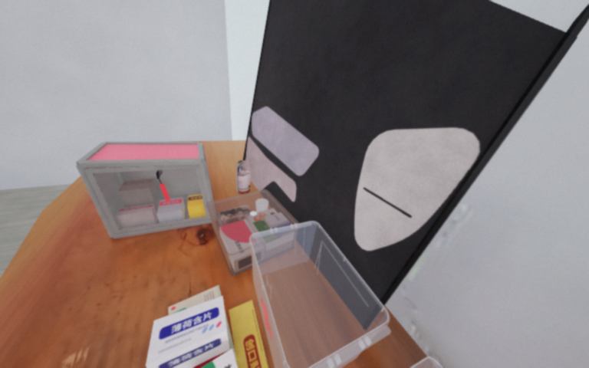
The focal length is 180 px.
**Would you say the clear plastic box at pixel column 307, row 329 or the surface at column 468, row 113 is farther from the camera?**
clear plastic box at pixel column 307, row 329

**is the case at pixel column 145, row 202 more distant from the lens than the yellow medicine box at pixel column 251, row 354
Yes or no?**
yes

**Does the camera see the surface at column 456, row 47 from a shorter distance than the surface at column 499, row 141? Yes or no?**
no

